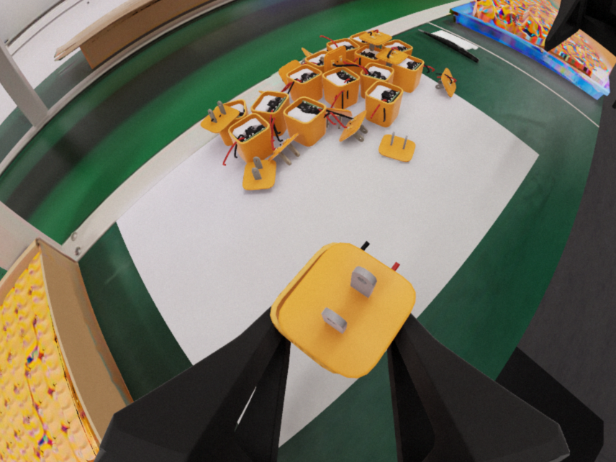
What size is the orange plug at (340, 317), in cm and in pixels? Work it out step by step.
True size ≈ 3.4 cm
Endpoints: (313, 356), (381, 261)
Size in pixels = √((381 − 313)² + (356 − 261)²) = 117 px
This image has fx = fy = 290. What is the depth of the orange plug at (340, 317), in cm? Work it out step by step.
Distance from the camera = focal length × true size / size in pixels = 290 × 3.4 / 117 = 8.4 cm
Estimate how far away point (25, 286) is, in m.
0.142
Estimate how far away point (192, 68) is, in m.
0.380
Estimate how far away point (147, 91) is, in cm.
35.8
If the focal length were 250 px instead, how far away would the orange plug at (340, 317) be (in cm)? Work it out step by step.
Distance from the camera = focal length × true size / size in pixels = 250 × 3.4 / 117 = 7.3 cm
